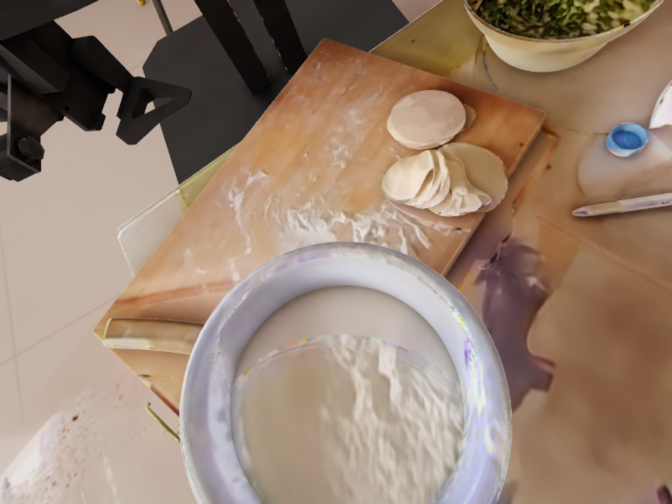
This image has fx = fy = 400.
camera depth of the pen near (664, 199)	0.375 m
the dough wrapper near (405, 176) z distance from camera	0.416 m
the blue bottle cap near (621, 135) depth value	0.416 m
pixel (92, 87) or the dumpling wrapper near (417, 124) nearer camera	pixel (92, 87)
